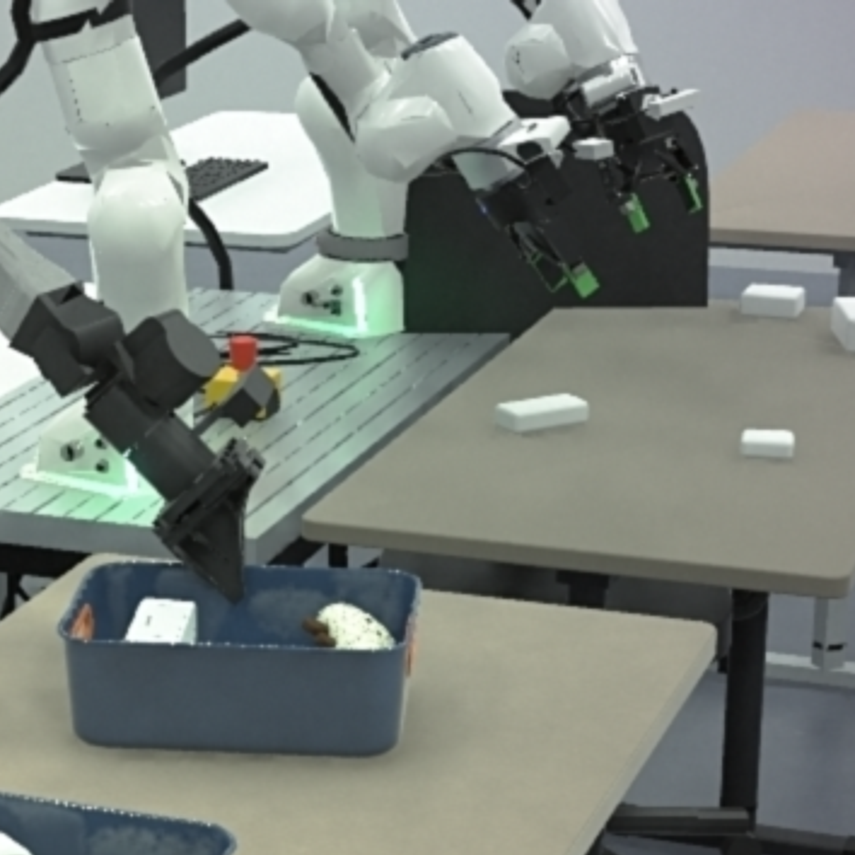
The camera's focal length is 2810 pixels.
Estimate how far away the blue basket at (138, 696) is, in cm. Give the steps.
Physical size ≈ 27.3 cm
Edges: (63, 654), (412, 664)
Size in pixels = √((412 - 63)² + (664 - 654)²) = 349 px
Distance from the camera = focal length × physical size / size in pixels = 2810 × 27.3 / 349 = 219.8 cm
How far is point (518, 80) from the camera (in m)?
3.735
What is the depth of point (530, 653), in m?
2.415
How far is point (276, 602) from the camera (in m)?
2.359
